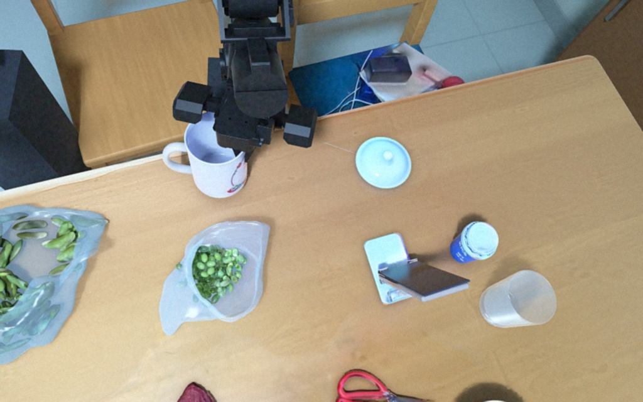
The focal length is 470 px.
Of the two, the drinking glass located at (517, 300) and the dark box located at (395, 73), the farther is the dark box.
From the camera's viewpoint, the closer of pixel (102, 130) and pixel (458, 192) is pixel (458, 192).
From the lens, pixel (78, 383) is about 66cm away.
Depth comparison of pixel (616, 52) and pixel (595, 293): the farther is pixel (616, 52).
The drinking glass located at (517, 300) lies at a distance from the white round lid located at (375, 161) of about 33cm.
